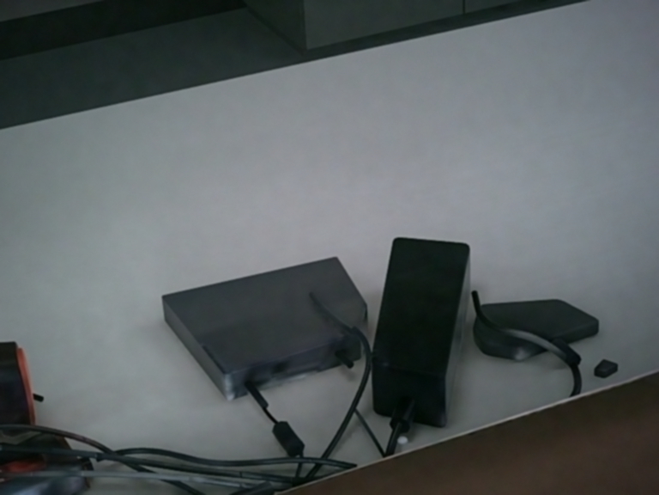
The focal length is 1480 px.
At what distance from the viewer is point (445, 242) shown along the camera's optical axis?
1.34m

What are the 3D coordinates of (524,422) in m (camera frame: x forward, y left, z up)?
(1.174, -0.155, -0.139)

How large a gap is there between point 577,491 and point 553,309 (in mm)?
244

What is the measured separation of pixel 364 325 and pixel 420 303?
0.06 meters

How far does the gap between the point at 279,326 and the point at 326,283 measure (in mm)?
79

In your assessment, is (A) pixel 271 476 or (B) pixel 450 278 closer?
(A) pixel 271 476

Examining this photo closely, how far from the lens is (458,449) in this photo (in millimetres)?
1149

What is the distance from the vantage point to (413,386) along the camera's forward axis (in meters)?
1.18

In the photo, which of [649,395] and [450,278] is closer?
[649,395]

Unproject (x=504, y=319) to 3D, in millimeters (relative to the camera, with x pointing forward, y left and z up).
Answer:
(1299, -153, -63)

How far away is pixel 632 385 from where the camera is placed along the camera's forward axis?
1209 millimetres

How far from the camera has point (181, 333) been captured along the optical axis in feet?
4.30

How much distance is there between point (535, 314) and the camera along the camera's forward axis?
130.2 centimetres

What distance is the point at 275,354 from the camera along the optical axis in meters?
1.25

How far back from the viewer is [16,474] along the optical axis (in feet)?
3.67

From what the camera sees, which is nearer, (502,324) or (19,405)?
(19,405)

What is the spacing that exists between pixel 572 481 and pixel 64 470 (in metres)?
0.39
